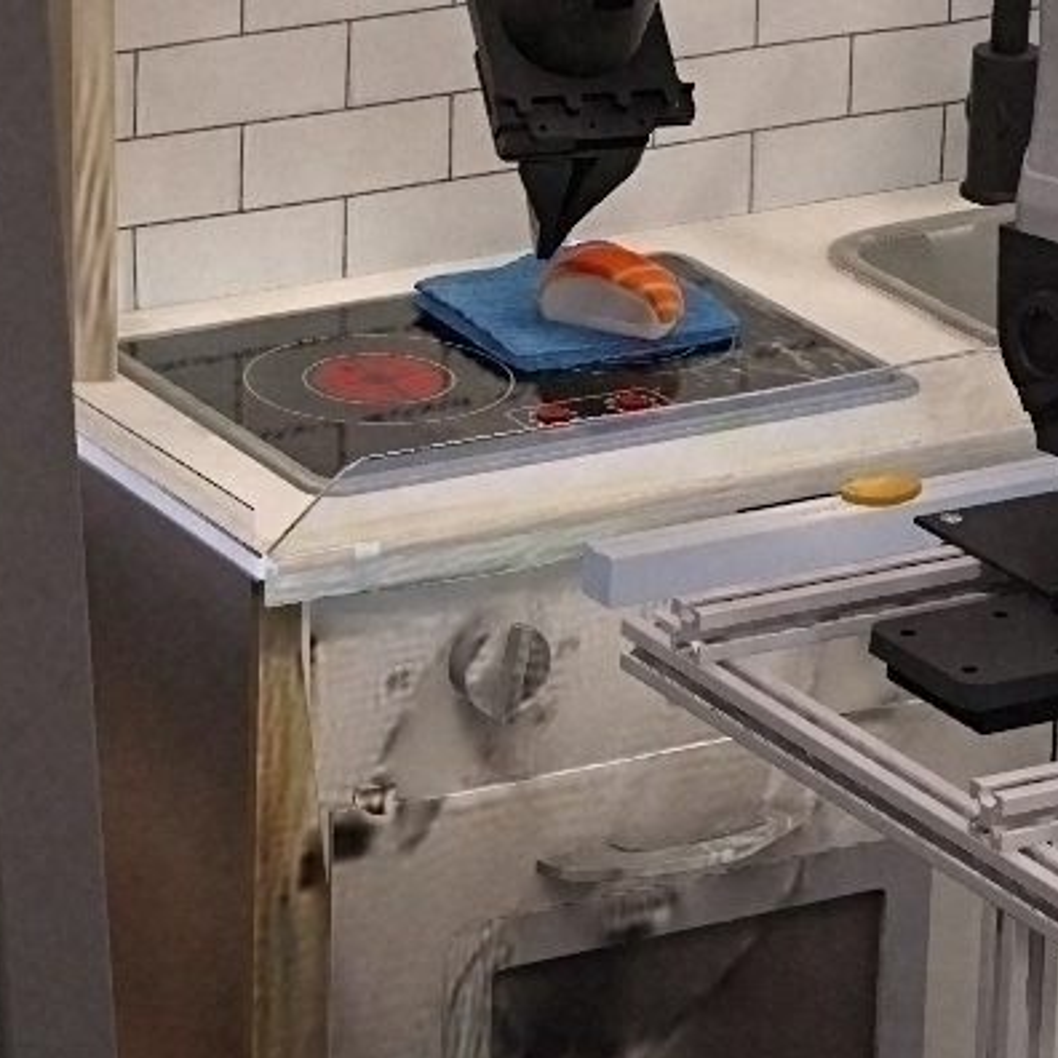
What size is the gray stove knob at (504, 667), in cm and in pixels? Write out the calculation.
Physical size ≈ 4.0 cm
Edge pixels: (459, 634), (539, 693)
Size in pixels = √((539 − 459)² + (693 − 634)²) = 99 px
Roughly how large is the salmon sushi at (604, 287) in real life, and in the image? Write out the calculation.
Physical size ≈ 5.8 cm
Edge pixels: (542, 275), (683, 303)
Size in pixels = √((683 − 542)² + (303 − 275)²) = 144 px
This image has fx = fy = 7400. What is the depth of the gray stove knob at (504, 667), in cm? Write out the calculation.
Distance = focal length × physical size / size in pixels = 7400 × 4.0 / 99 = 299.0 cm
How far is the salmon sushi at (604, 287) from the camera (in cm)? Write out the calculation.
Distance = focal length × physical size / size in pixels = 7400 × 5.8 / 144 = 298.1 cm
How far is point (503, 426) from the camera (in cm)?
290.3
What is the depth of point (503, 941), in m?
2.892
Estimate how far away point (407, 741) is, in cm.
284.2
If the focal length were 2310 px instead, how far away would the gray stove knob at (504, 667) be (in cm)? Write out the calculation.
Distance = focal length × physical size / size in pixels = 2310 × 4.0 / 99 = 93.3 cm
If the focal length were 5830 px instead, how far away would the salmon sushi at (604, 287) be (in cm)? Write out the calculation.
Distance = focal length × physical size / size in pixels = 5830 × 5.8 / 144 = 234.8 cm
